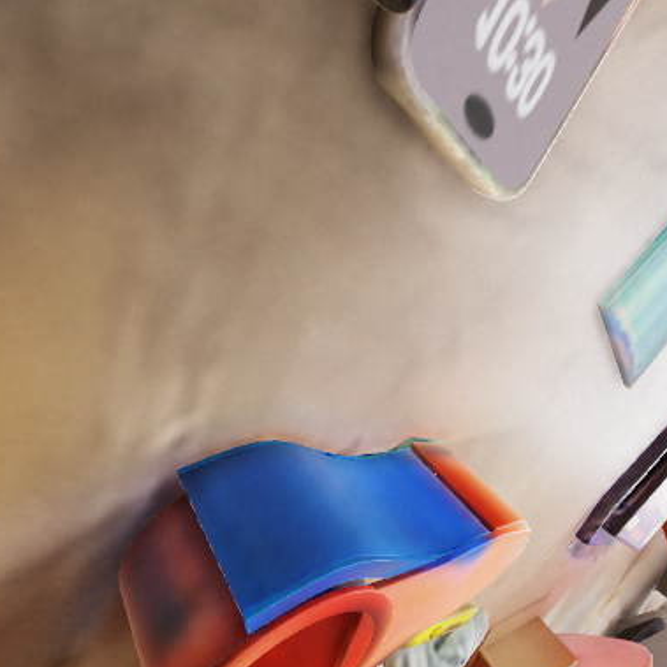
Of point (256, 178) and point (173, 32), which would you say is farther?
point (256, 178)

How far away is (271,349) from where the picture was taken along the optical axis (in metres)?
0.17

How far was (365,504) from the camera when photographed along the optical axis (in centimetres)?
18.7

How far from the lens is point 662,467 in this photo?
0.48 meters

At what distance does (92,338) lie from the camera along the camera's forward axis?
136 millimetres

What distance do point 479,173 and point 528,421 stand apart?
0.20 meters

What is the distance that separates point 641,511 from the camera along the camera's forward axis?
49.3 centimetres

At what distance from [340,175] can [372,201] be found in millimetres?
16

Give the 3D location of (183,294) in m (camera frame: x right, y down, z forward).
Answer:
(-0.041, -0.011, 0.143)

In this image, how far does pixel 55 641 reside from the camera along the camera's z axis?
0.604 feet

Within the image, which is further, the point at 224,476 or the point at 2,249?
the point at 224,476

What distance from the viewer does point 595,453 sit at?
410mm

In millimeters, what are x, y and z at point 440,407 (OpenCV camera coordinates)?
(55, 37, 242)

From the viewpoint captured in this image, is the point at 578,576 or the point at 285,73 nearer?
the point at 285,73

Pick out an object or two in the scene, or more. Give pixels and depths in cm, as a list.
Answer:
- tape dispenser [240, 601]: 13.3 cm
- purple pack [632, 530]: 52.0 cm

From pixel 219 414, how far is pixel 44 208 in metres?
0.08

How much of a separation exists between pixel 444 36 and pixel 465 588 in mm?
204

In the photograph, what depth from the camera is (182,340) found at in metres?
0.15
